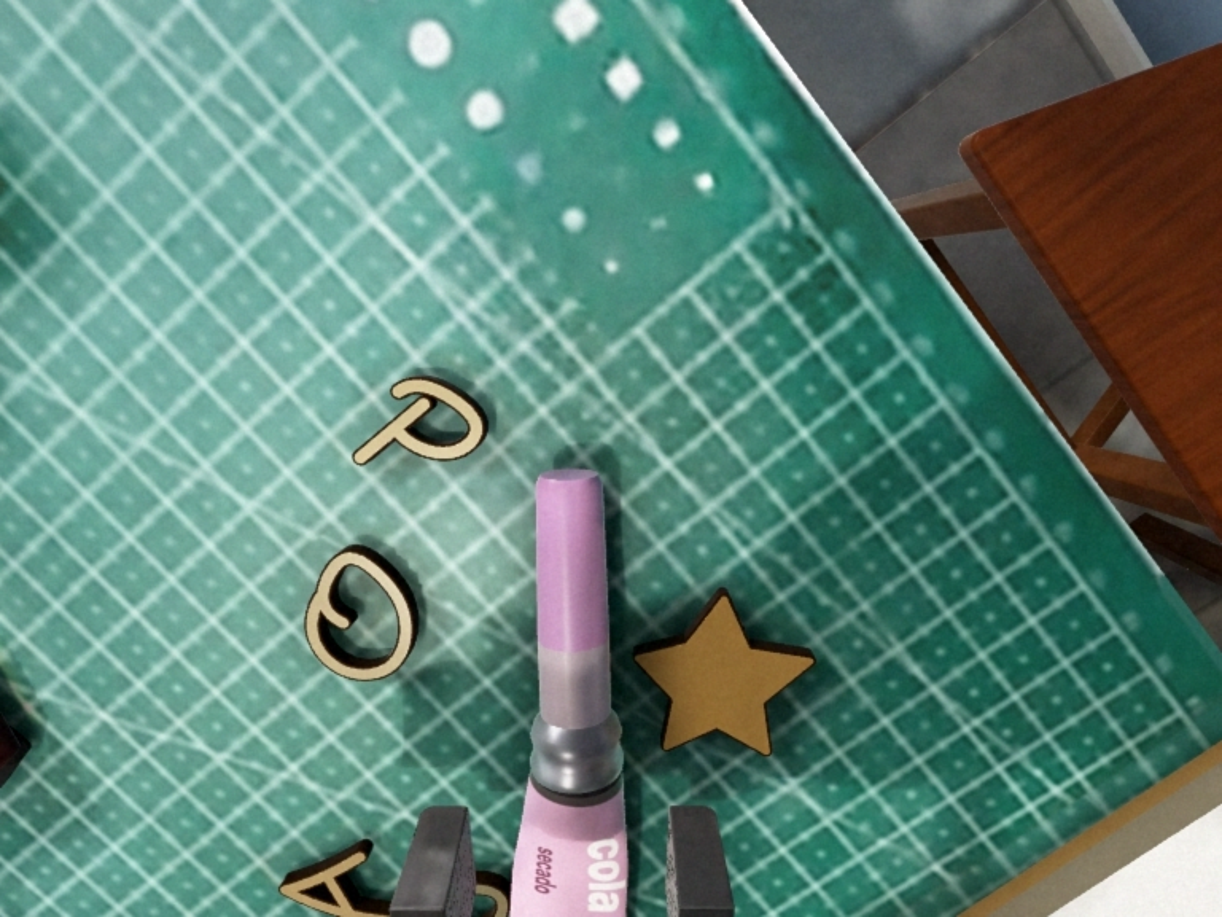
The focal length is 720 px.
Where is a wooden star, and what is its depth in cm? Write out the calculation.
Pixel: (712, 653)
Edges: (653, 640), (768, 722)
Size in the image = √((768 - 653)² + (722 - 640)²) = 141 px
Actual size ≈ 2.4 cm
Depth = focal length × actual size / size in the image = 720 × 2.4 / 141 = 12.3 cm
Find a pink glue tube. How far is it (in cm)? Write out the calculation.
Pixel: (587, 836)
Edges: (528, 777), (622, 777)
Size in the image = 622 - 528 = 94 px
Actual size ≈ 1.6 cm
Depth = focal length × actual size / size in the image = 720 × 1.6 / 94 = 12.3 cm
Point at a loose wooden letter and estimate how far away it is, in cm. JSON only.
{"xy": [331, 900], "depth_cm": 13.8}
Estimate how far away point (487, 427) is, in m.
0.118
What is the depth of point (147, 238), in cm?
11.6
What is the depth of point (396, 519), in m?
0.124
